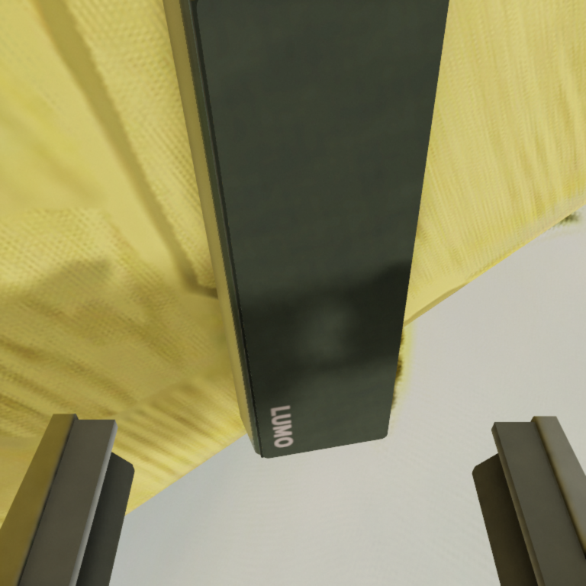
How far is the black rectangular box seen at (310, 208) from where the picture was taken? approx. 132 mm
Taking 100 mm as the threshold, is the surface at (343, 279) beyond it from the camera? yes
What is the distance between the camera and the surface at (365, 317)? approx. 162 mm
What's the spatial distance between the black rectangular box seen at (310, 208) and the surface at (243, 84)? approx. 34 mm
